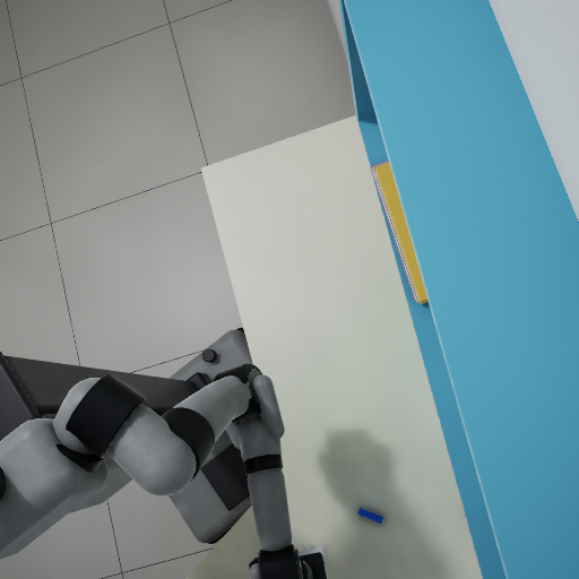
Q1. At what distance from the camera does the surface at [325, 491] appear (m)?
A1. 1.3

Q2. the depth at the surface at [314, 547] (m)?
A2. 1.3

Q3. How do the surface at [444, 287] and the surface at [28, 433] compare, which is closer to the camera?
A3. surface at [444, 287]

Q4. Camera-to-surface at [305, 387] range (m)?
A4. 1.3

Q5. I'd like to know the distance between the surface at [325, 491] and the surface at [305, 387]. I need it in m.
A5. 0.2

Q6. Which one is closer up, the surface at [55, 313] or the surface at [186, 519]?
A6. surface at [186, 519]

